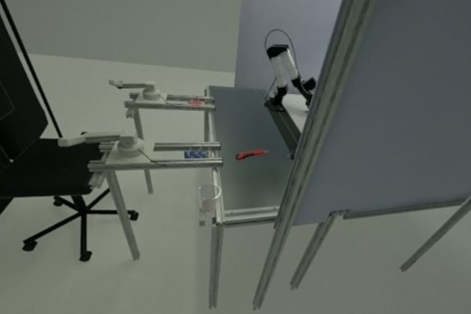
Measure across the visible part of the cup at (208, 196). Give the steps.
Physical size: about 10.0 cm
Edge pixels: (208, 183), (208, 212)
Apparent size = 212 - 183 = 29 px
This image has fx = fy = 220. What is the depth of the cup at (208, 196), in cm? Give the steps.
Distance = focal length * physical size / apparent size = 220 * 10.0 / 29 = 75.9 cm
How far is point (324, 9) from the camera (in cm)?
157.2
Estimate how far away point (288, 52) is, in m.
1.380
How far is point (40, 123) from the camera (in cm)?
156.7
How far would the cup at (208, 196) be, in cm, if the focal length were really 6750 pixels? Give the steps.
Distance = focal length * physical size / apparent size = 6750 * 10.0 / 29 = 2327.6 cm
